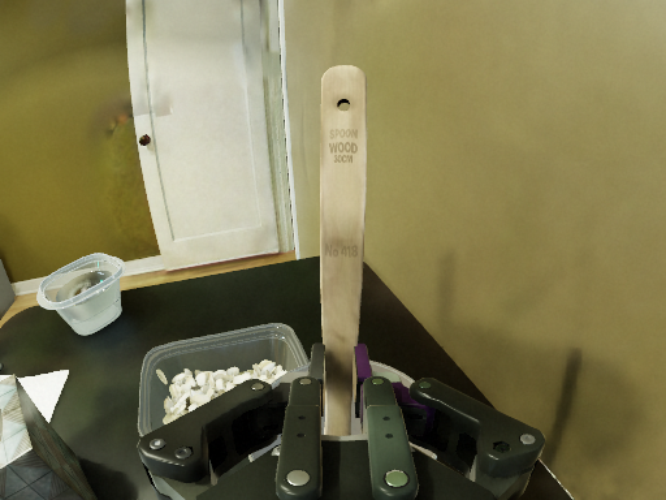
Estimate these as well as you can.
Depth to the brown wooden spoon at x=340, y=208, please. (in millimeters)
158 mm
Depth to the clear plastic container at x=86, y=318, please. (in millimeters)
448 mm
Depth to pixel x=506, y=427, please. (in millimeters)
92 mm
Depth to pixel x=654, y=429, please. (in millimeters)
145 mm
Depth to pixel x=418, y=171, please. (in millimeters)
441 mm
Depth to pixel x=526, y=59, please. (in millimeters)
225 mm
